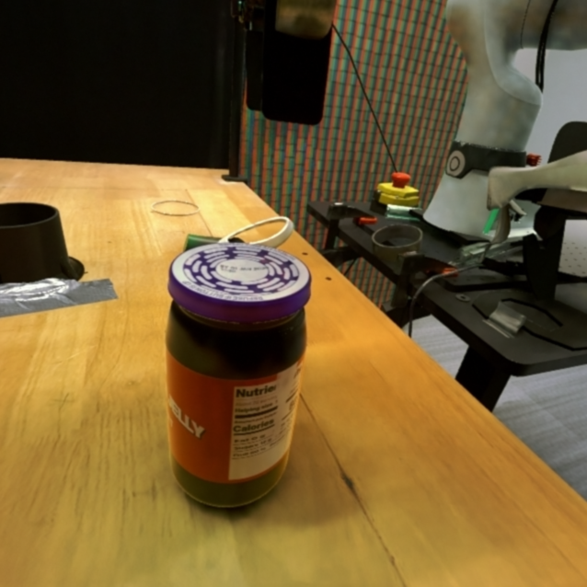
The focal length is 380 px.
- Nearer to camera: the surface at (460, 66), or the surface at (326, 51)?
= surface at (326, 51)
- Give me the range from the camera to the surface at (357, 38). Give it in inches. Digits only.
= 47.9
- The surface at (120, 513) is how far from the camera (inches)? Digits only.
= 7.8
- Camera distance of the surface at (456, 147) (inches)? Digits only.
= 24.8
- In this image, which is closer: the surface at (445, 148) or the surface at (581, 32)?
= surface at (581, 32)
